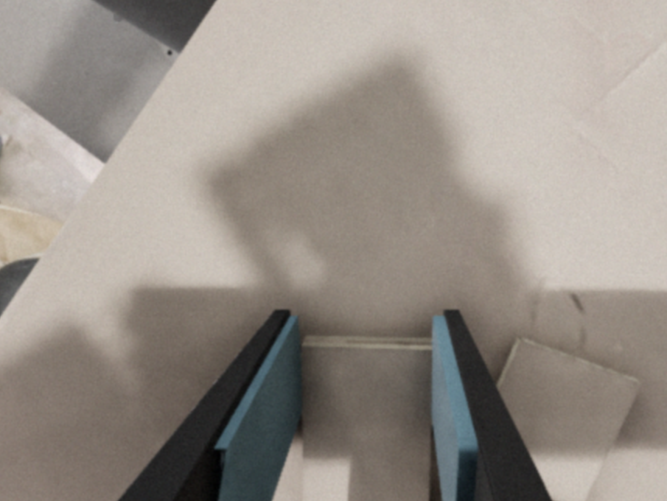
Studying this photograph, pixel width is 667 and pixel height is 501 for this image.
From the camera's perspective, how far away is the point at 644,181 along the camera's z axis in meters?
0.071

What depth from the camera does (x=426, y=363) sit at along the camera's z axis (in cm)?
8.9

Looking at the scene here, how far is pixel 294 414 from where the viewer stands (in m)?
0.093

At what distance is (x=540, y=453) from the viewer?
3.56 inches

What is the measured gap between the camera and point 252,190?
0.095 meters

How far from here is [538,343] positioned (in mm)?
87

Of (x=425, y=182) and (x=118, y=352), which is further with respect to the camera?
(x=118, y=352)

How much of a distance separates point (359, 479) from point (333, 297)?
5.2 centimetres

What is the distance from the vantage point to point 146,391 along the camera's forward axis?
116 millimetres

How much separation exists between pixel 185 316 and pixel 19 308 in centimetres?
4.9

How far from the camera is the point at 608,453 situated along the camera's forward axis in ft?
0.293

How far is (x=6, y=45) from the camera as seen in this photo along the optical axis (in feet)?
1.708

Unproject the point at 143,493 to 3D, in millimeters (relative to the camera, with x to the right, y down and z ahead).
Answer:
(-23, 31, 53)

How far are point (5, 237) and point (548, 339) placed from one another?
134.2 centimetres

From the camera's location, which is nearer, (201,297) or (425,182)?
(425,182)

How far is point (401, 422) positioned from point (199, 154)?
3.63 inches

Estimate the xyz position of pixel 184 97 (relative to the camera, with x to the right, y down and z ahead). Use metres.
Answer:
(-0.038, -0.042, 0.094)

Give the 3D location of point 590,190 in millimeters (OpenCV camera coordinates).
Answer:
(69, -16, 74)

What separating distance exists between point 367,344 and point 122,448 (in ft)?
0.274

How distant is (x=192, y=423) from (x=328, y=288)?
0.044 metres
